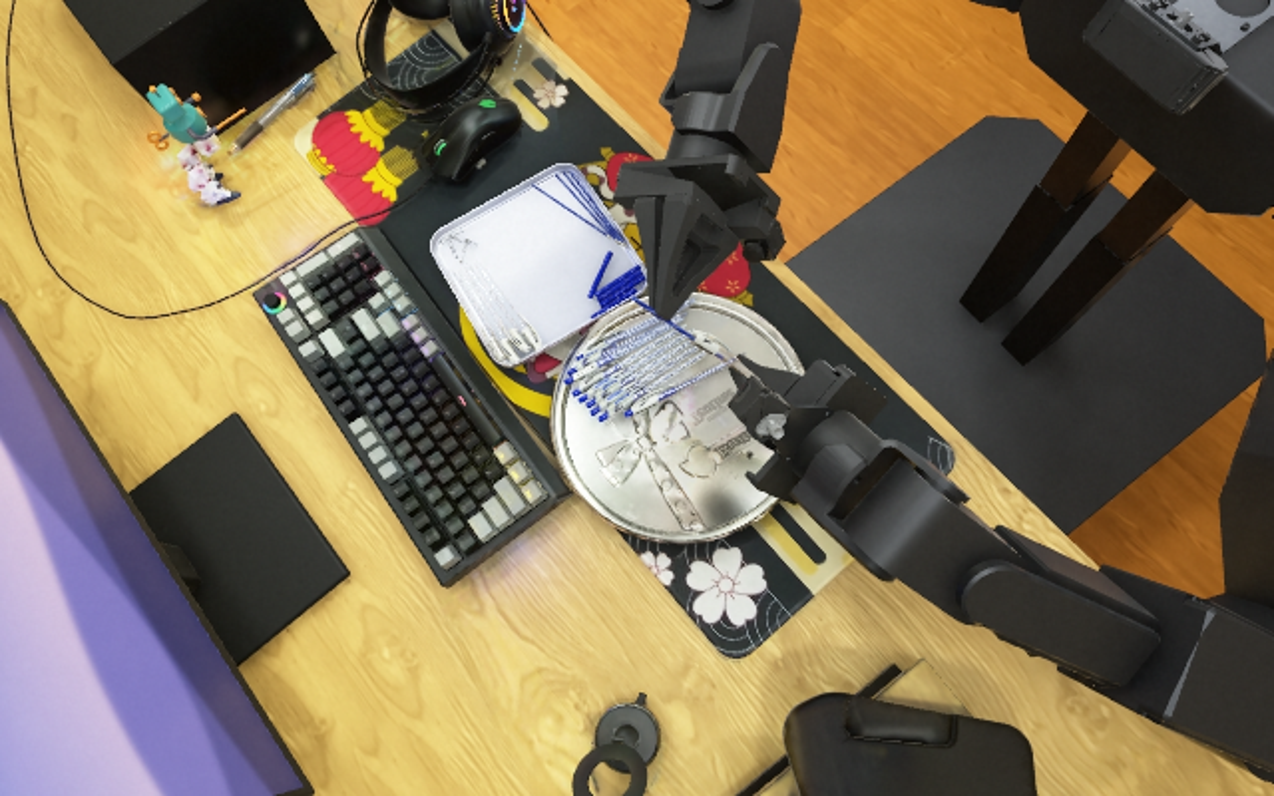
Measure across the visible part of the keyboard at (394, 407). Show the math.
True size ≈ 14.9 cm
Opposite edges: (348, 442), (469, 353)
Size in pixels = √((469 − 348)² + (442 − 353)²) = 150 px
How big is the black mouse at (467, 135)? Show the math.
True size ≈ 11.7 cm
Opposite edges: (430, 166), (511, 101)
Size in pixels = √((511 − 430)² + (166 − 101)²) = 104 px
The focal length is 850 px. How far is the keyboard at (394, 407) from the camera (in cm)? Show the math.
Depth = focal length × true size / size in pixels = 850 × 14.9 / 150 = 84.4 cm
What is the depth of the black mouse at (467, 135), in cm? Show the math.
Depth = focal length × true size / size in pixels = 850 × 11.7 / 104 = 95.6 cm
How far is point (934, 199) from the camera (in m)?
1.443
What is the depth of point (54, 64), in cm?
105.8
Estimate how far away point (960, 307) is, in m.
1.380
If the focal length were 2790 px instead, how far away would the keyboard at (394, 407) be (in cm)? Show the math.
Depth = focal length × true size / size in pixels = 2790 × 14.9 / 150 = 277.1 cm
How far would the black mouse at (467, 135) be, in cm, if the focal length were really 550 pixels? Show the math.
Depth = focal length × true size / size in pixels = 550 × 11.7 / 104 = 61.9 cm
